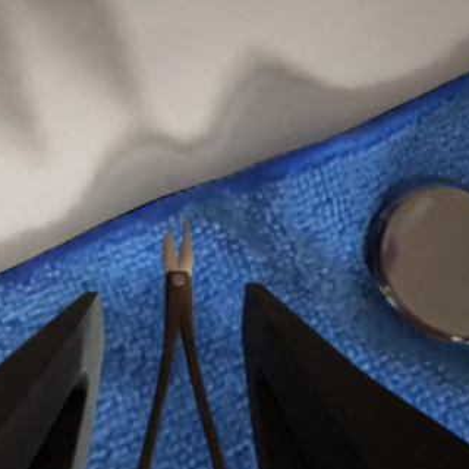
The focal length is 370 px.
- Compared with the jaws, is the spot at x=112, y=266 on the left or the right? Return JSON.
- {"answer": "left"}
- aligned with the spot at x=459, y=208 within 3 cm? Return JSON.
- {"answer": false}
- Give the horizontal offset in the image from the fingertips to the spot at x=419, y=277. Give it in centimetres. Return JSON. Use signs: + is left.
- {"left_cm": -6.4}
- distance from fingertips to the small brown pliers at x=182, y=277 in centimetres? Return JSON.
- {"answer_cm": 1.6}
